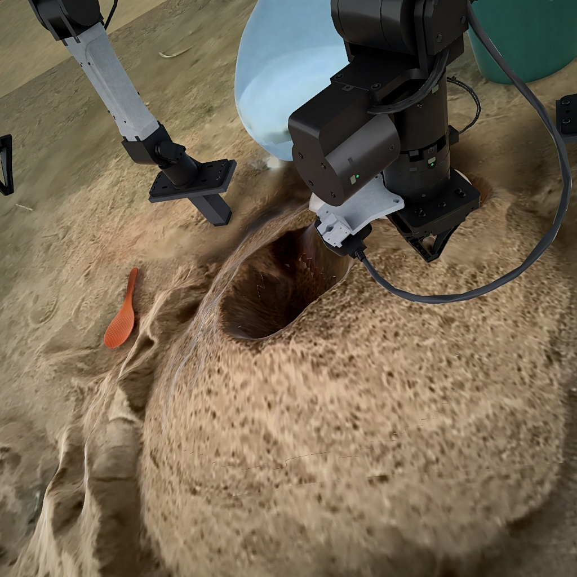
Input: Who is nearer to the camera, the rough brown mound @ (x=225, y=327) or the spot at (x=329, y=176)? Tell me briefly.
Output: The spot at (x=329, y=176) is closer to the camera.
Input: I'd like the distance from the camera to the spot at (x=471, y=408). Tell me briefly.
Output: Somewhere near 551 mm.
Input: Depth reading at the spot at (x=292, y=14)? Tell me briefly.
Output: 919 mm or so.
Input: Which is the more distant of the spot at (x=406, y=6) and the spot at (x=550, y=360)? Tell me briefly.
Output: The spot at (x=550, y=360), I'd say.
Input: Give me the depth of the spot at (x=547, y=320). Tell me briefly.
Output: Around 611 mm.
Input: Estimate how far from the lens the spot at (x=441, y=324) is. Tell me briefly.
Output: Somewhere near 585 mm.
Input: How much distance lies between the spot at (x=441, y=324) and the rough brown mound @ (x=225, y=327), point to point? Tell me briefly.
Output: About 276 mm.
